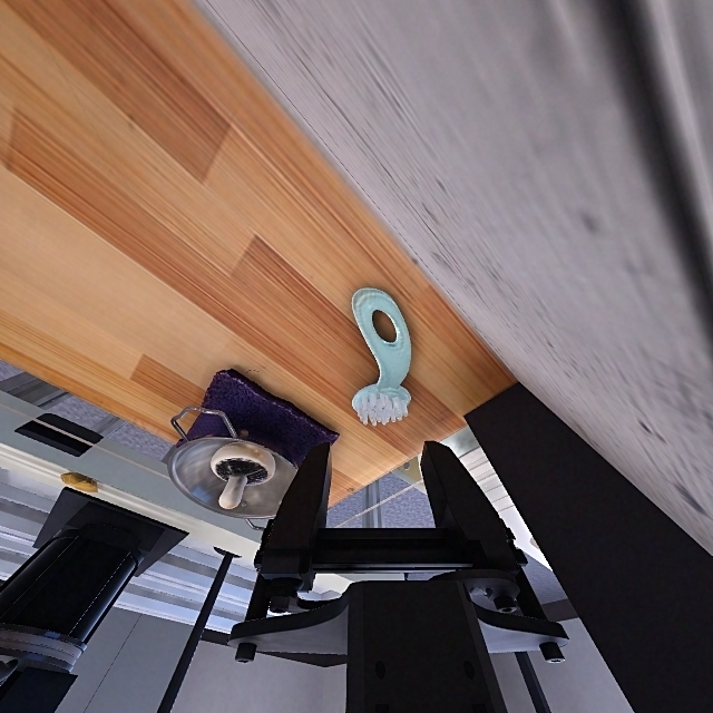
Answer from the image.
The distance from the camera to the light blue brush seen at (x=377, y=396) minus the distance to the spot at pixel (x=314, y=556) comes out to seven centimetres.
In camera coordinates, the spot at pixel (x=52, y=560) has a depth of twenty-one centimetres.
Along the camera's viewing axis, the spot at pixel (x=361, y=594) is five centimetres out.
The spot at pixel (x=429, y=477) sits eleven centimetres from the camera.
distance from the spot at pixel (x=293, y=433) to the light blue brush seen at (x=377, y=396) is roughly eight centimetres
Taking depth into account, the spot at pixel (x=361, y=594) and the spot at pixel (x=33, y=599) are thirty-five centimetres apart.
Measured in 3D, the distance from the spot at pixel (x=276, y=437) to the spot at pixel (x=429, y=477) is twelve centimetres.
